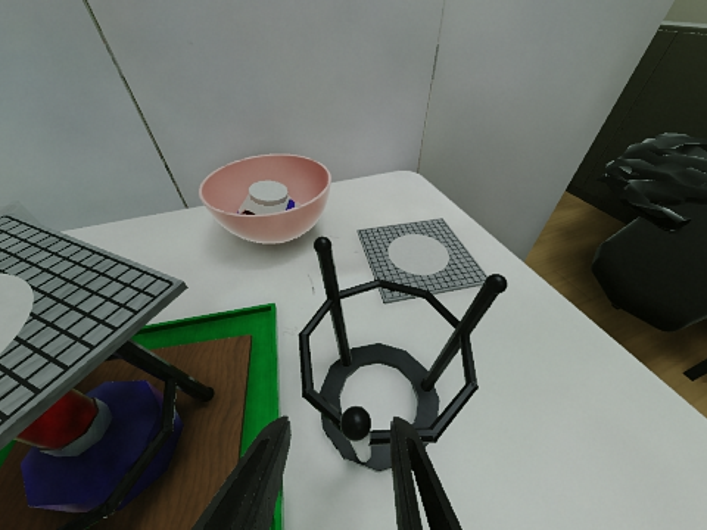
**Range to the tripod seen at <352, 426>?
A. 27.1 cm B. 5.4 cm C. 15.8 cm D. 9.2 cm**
D. 9.2 cm

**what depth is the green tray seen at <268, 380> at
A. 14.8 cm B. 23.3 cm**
B. 23.3 cm

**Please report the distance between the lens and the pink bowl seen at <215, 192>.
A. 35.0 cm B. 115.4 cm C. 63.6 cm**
A. 35.0 cm

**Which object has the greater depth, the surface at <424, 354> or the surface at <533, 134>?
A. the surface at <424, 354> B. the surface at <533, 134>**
B. the surface at <533, 134>

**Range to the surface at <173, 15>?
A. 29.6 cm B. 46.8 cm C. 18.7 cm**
A. 29.6 cm

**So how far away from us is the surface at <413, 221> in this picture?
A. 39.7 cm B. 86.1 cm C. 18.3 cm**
A. 39.7 cm

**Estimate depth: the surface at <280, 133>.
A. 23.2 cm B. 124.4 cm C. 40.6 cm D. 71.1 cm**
C. 40.6 cm

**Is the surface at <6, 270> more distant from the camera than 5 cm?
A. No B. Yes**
B. Yes

